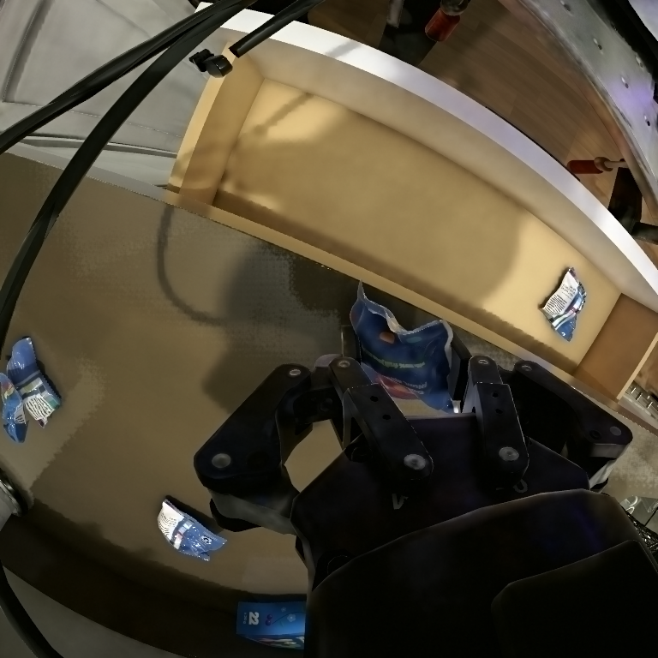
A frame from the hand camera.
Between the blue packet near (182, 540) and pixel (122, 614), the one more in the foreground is the blue packet near (182, 540).
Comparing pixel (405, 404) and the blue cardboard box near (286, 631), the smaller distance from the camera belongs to pixel (405, 404).
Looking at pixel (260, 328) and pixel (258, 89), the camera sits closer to pixel (260, 328).
